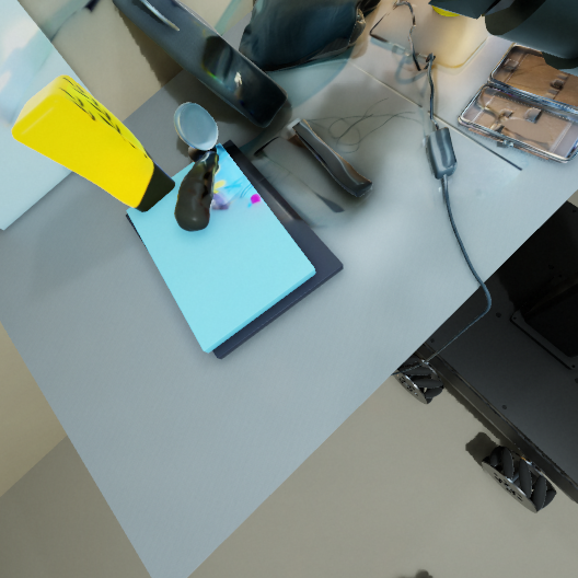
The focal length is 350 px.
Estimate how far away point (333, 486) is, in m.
1.085
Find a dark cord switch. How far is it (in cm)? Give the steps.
Pixel: (442, 149)
Edge pixels: (435, 130), (447, 177)
Span in the image = √((447 − 435)² + (177 − 130)²) = 49 px
True span ≈ 7.3 cm
Distance from the camera = focal length × true span ÷ span in the image = 350 × 7.3 ÷ 49 = 52.1 cm
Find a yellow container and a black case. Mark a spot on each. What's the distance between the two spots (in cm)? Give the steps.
Yellow container: pixel (66, 129), depth ≈ 42.2 cm
Black case: pixel (183, 26), depth ≈ 42.6 cm
Gap across the image ≈ 19.0 cm
Depth gap = 42.6 − 42.2 = 0.4 cm
Total distance = √(gap across the image² + depth gap²) = √(19.0² + 0.4²) = 19.0 cm
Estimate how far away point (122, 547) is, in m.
1.147
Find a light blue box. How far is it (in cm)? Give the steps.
Pixel: (254, 254)
Edge pixels: (166, 282), (269, 207)
Span in the image = √((269 − 166)² + (282 − 207)²) = 127 px
True span ≈ 18.5 cm
Distance from the camera = focal length × true span ÷ span in the image = 350 × 18.5 ÷ 127 = 51.0 cm
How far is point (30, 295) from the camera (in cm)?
58.0
